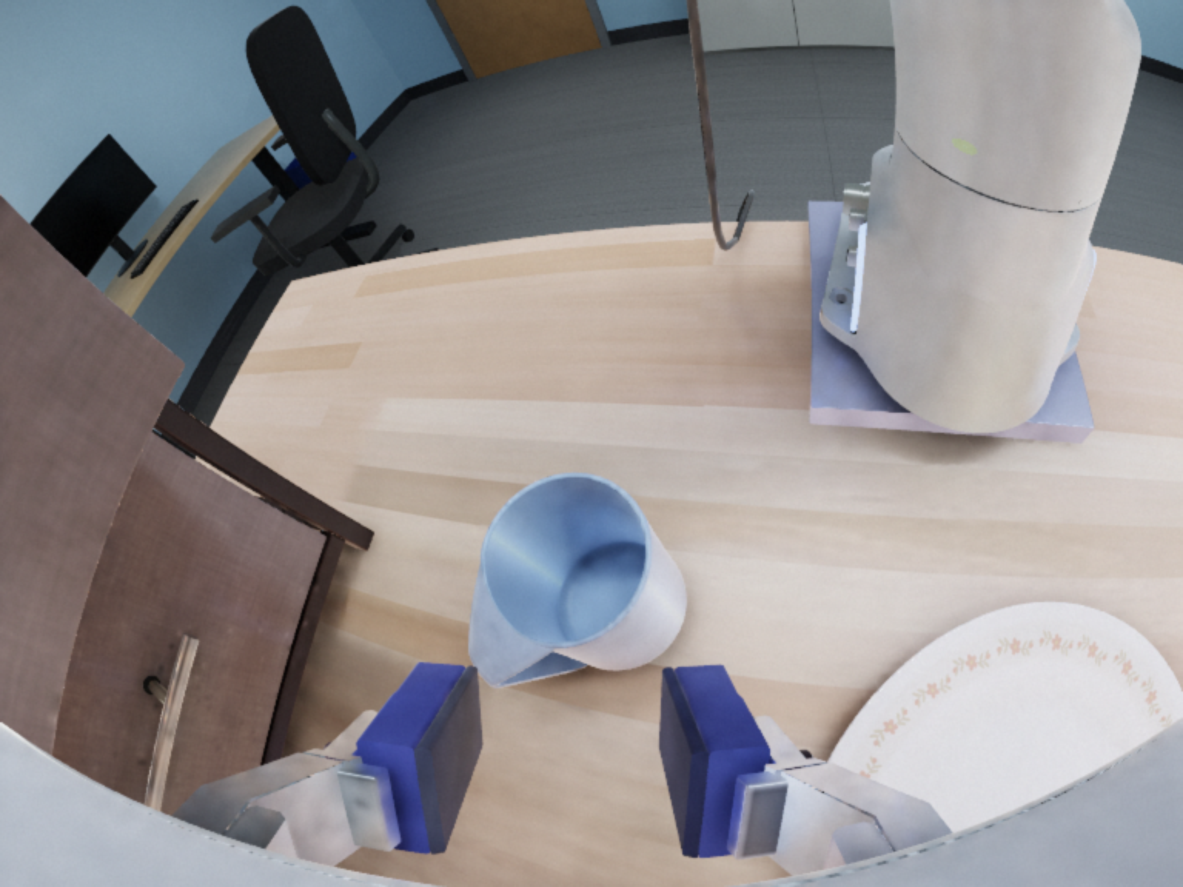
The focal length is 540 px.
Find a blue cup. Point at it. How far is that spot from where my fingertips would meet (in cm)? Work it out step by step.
Where the fingertips would meet: pixel (570, 710), depth ≈ 9.6 cm
Blue cup: pixel (530, 610), depth ≈ 26.9 cm
Forward = object depth - fingertip depth = 26.9 - 9.6 = 17.3 cm
Right of the fingertips ≈ -2.7 cm
Down from the fingertips ≈ 3.4 cm
Total distance = sqrt(forward^2 + right^2 + down^2) = sqrt(17.3^2 + (-2.7)^2 + 3.4^2) = 17.8 cm
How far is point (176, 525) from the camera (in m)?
0.238
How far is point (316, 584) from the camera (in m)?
0.340
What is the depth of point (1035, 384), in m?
0.226
